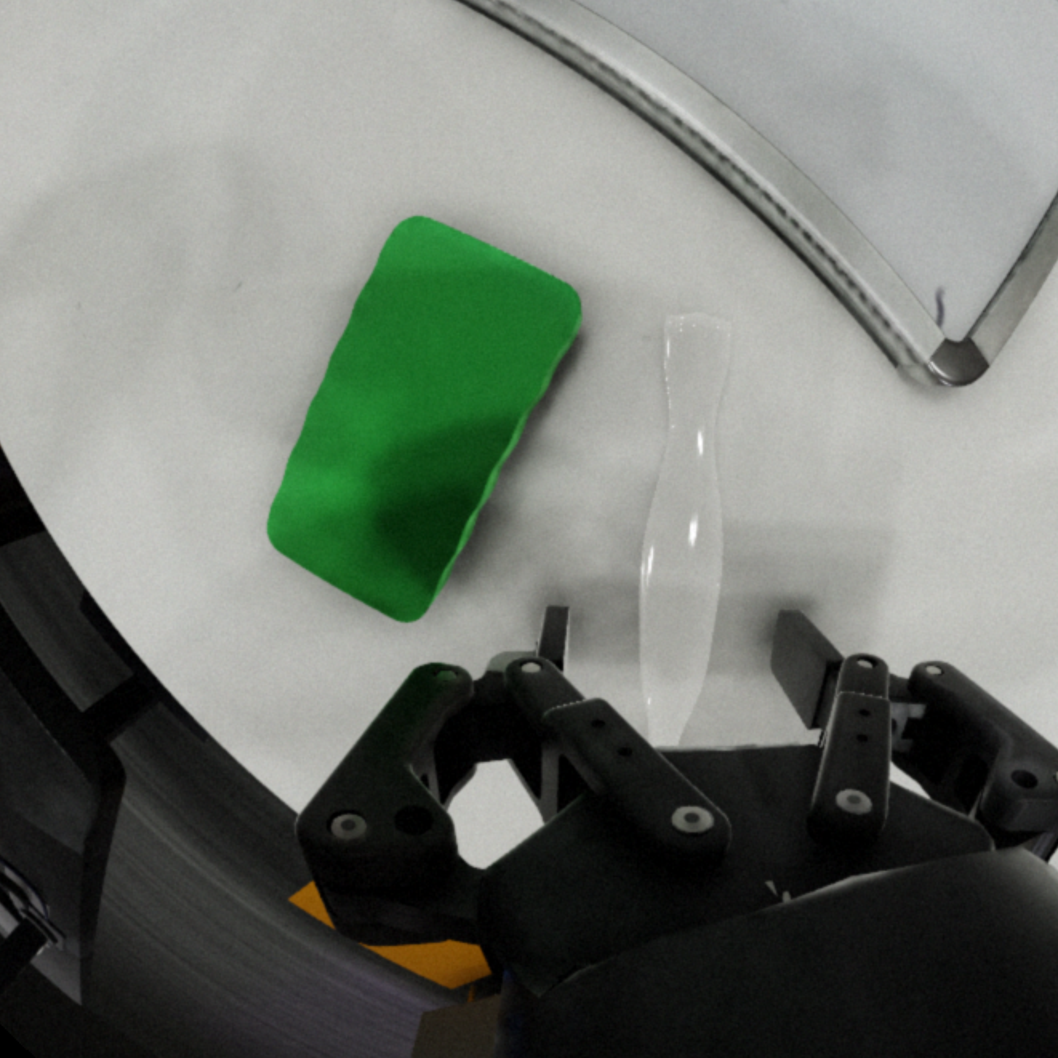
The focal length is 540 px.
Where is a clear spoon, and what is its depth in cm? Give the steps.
Pixel: (682, 612)
Endpoints: (646, 528), (721, 532)
Apparent span = √((721 - 646)² + (532 - 528)²) = 75 px
True span ≈ 2.2 cm
Distance = focal length · true span / apparent span = 540 · 2.2 / 75 = 15.8 cm
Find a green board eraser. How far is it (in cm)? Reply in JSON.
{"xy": [431, 376], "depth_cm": 13.3}
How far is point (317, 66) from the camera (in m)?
0.133
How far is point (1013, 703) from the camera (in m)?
0.167
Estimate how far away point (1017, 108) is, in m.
0.112
